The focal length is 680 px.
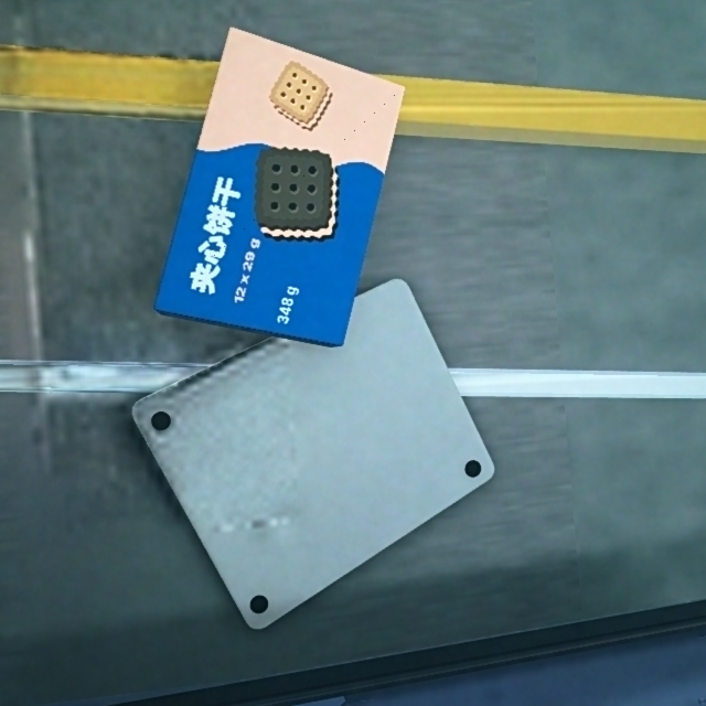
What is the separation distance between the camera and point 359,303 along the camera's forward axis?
0.564 metres

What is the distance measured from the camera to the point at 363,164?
1.684 feet

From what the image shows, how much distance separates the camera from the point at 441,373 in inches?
22.76

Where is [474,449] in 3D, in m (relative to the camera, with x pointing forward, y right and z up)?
(0.584, 0.105, -0.083)

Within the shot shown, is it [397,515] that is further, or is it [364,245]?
[397,515]

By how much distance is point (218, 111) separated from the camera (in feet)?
1.618

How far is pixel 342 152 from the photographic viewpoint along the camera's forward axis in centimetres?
51.0

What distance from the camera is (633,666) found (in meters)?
0.408

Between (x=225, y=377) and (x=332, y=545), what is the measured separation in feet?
0.539

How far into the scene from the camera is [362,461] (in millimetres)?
564

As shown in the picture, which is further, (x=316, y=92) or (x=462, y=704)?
(x=316, y=92)

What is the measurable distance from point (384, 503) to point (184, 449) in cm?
17.1

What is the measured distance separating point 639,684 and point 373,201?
363mm

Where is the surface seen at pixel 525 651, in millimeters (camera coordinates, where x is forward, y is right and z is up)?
(428, 109, -189)

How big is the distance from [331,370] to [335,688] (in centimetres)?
24.3

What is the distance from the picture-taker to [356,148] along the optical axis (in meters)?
0.512

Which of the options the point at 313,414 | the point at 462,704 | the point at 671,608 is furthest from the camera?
the point at 313,414
